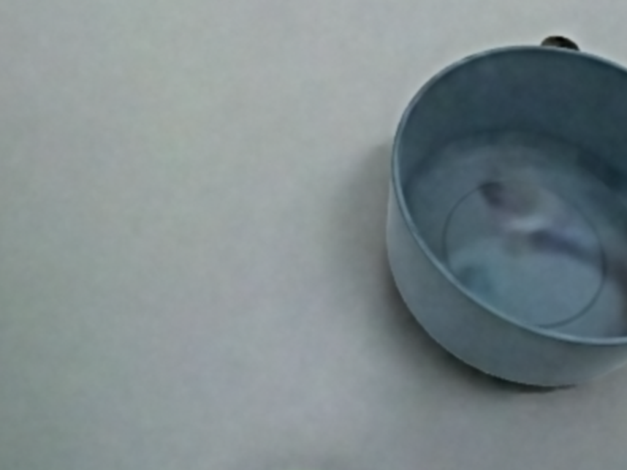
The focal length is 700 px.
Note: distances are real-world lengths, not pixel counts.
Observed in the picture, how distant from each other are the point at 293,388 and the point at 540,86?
0.143m

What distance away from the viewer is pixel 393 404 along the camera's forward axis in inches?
9.27

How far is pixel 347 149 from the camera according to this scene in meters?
0.285

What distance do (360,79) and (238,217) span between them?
86 mm

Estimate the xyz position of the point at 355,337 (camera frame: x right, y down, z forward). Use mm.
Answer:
(15, 36, 246)

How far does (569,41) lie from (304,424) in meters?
0.216

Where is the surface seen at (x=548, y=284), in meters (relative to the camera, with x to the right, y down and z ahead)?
(0.087, 0.018, 0.252)

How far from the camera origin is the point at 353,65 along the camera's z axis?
12.12 inches

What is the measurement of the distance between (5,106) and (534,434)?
239 millimetres

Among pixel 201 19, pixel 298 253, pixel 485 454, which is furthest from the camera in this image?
pixel 201 19

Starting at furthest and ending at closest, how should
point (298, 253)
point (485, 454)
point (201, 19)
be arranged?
point (201, 19)
point (298, 253)
point (485, 454)

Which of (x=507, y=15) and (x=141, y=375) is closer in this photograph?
(x=141, y=375)

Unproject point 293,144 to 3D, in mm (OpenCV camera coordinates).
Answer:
(-8, -37, 286)

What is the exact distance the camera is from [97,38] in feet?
1.023

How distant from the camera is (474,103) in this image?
259mm

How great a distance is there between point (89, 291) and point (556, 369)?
0.159 m

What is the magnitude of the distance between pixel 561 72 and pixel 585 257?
0.071 meters

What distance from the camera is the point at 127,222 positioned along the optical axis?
0.877 ft

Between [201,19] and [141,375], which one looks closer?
[141,375]

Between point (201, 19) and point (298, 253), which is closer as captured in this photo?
point (298, 253)

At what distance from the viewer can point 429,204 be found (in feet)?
0.882

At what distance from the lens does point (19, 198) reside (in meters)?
0.272

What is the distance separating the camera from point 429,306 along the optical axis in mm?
221
